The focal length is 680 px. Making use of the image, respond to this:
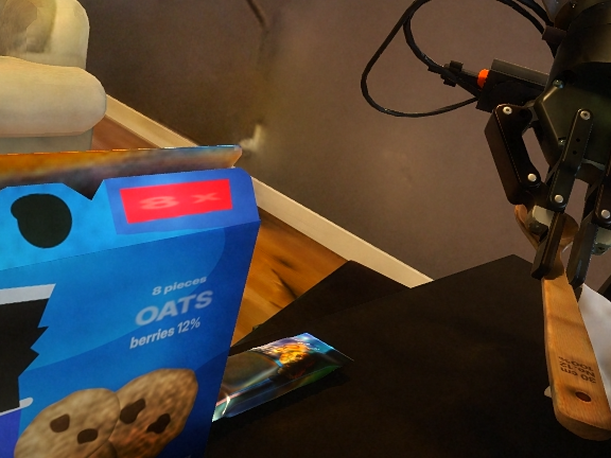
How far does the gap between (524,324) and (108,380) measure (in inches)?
17.24

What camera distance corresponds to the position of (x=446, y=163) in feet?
7.297

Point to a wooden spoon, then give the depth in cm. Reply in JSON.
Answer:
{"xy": [581, 368], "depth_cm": 29.6}

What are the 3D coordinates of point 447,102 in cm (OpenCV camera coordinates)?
(45.5, -40.7, 219.3)

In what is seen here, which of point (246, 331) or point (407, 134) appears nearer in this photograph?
point (246, 331)

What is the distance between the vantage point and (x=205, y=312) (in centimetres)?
32.1

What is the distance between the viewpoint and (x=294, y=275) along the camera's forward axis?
92.36 inches

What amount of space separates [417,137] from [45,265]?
211.8cm

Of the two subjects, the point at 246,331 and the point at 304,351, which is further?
the point at 246,331

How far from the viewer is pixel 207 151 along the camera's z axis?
0.317 metres

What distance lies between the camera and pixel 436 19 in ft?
7.156

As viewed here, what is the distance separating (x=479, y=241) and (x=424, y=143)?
372 millimetres

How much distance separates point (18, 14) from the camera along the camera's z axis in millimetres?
1640

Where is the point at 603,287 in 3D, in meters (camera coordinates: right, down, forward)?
(0.509, 0.101, 1.165)

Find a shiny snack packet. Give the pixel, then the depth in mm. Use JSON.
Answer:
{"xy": [237, 389], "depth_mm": 409}

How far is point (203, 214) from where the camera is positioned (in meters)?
0.299

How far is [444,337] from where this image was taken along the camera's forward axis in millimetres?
568

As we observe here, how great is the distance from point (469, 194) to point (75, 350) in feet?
6.593

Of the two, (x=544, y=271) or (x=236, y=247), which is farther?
(x=544, y=271)
